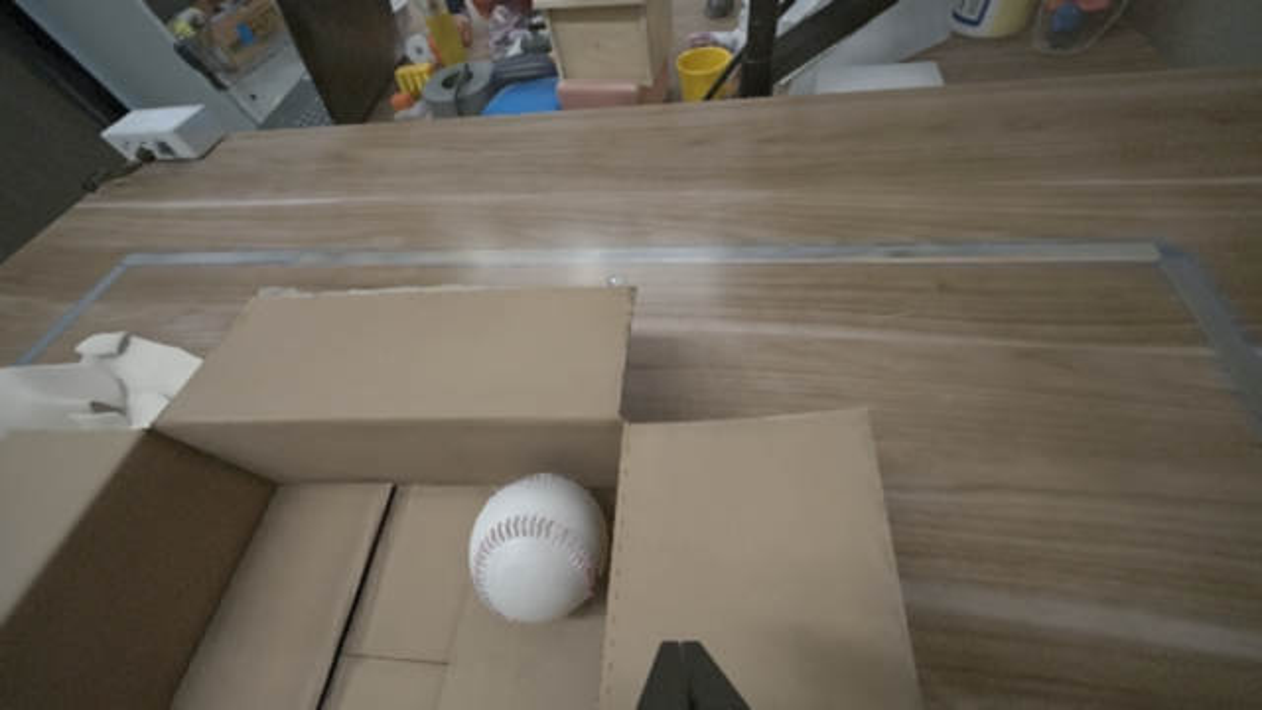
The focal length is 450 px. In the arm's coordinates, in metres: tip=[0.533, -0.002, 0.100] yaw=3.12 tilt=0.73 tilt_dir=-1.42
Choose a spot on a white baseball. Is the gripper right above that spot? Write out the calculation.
White baseball: pixel (533, 541)
Where the gripper would land: (690, 659)
Gap right in the image: about -0.071 m
Gap up in the image: about 0.045 m
Image right, in the arm's axes = (cos(yaw), sin(yaw)) = (cos(3.12), sin(3.12)) = (-1.000, 0.022)
Image up, in the arm's axes = (-sin(yaw), cos(yaw)) = (-0.022, -1.000)
Move = gap right * image right + gap up * image up = -0.071 * (-1.000, 0.022) + 0.045 * (-0.022, -1.000) = (0.070, -0.047) m
Target = tip + move = (0.533, -0.002) + (0.070, -0.047) = (0.603, -0.049) m
Length of the move = sqrt(0.070^2 + (-0.047)^2) = 0.084 m
Lined up (within 0.02 m)? 0.084 >= 0.02, so no
